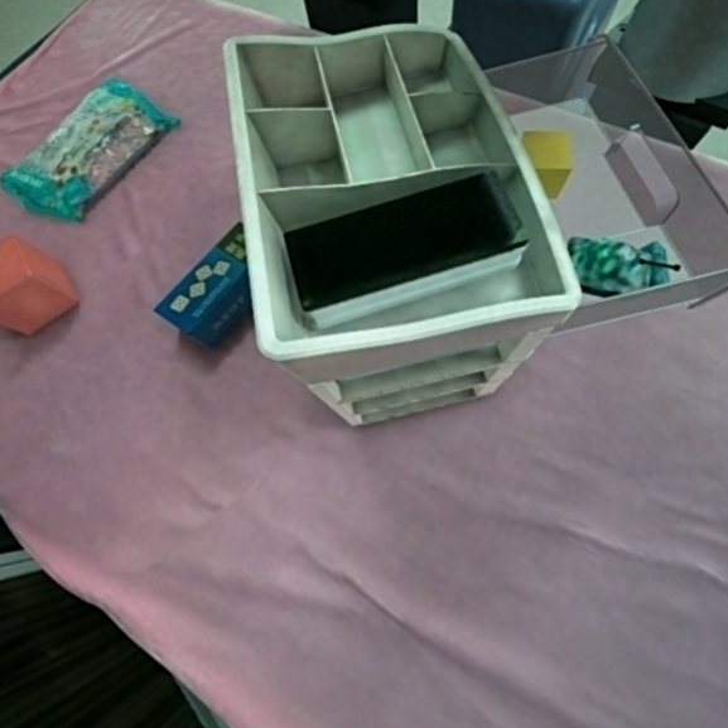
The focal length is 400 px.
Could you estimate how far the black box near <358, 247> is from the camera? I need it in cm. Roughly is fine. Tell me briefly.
The black box near <358, 247> sits about 20 cm away.
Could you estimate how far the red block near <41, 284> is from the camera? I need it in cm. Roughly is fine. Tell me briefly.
The red block near <41, 284> sits about 43 cm away.
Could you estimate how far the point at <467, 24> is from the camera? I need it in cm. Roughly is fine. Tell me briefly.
The point at <467, 24> sits about 61 cm away.
